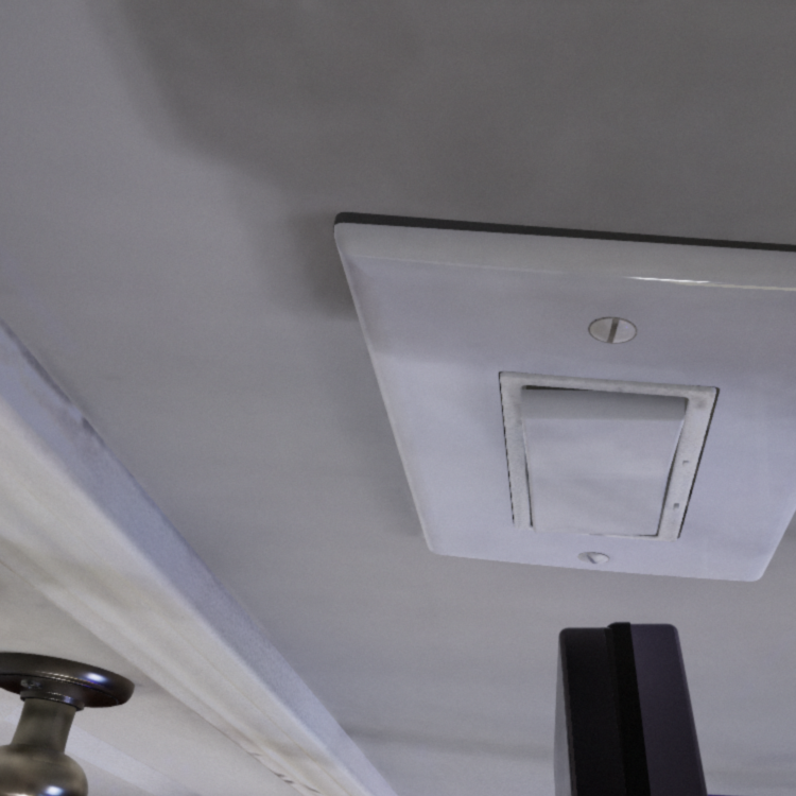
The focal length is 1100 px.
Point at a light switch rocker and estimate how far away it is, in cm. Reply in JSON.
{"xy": [608, 467], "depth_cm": 19.6}
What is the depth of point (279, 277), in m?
0.170
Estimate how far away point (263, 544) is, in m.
0.283
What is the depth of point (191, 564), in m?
0.292
